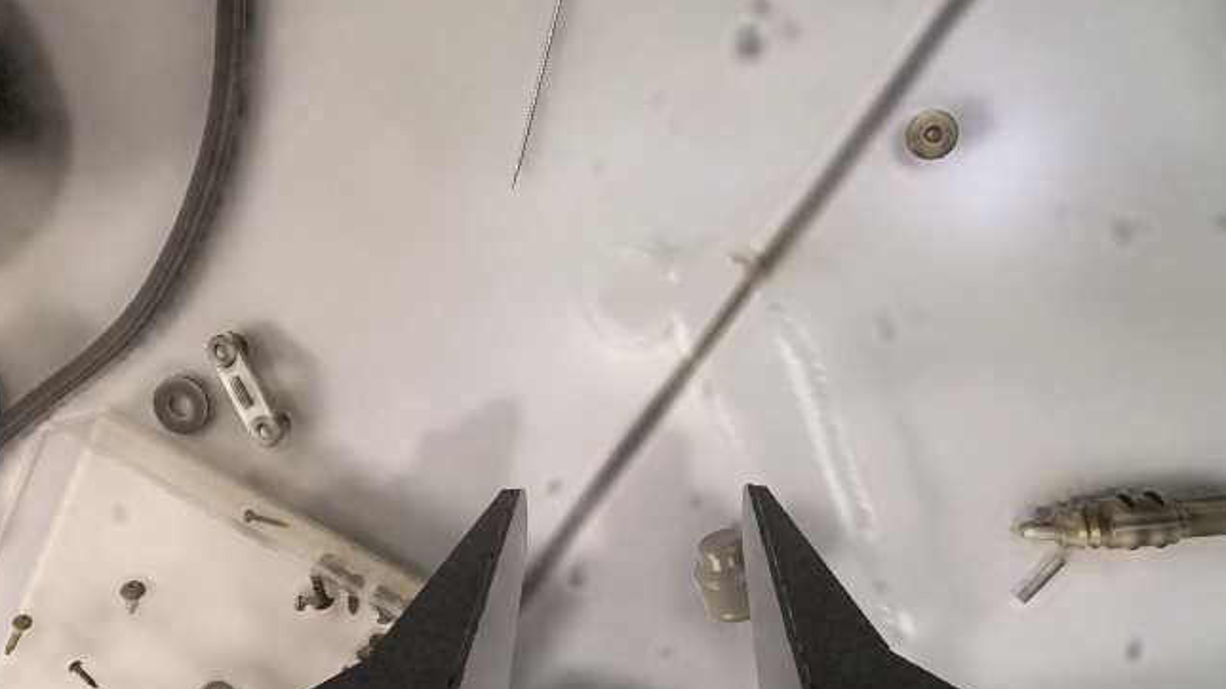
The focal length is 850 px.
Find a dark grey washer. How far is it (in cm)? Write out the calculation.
Position in the image: (183, 427)
Edges: (165, 380), (198, 430)
Size in the image = √((198 - 165)² + (430 - 380)²) = 60 px
Physical size ≈ 1.1 cm
Distance = focal length · physical size / size in the image = 850 · 1.1 / 60 = 15.6 cm
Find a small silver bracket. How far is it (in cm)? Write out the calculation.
Position in the image: (233, 375)
Edges: (219, 335), (278, 443)
Size in the image = √((278 - 219)² + (443 - 335)²) = 123 px
Physical size ≈ 2.3 cm
Distance = focal length · physical size / size in the image = 850 · 2.3 / 123 = 15.9 cm
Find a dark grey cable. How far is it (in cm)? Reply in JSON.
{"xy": [212, 177], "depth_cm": 15.1}
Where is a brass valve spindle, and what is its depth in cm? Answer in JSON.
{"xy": [1099, 530], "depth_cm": 13.8}
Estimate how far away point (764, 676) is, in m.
0.074
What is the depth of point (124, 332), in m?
0.158
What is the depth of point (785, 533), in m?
0.077
